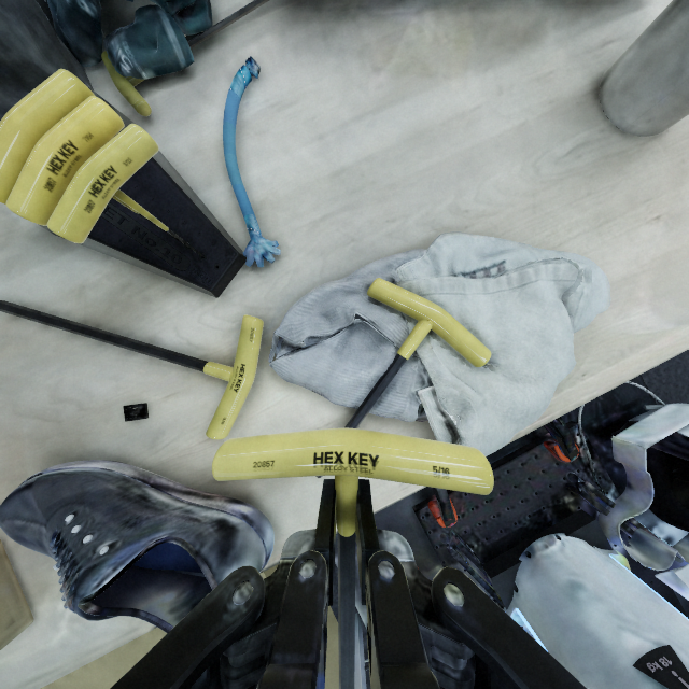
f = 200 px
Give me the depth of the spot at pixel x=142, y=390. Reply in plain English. 22.0 cm from the camera.
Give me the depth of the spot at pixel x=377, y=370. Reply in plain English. 20.0 cm from the camera.
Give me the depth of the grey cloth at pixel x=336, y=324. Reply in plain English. 19.8 cm from the camera.
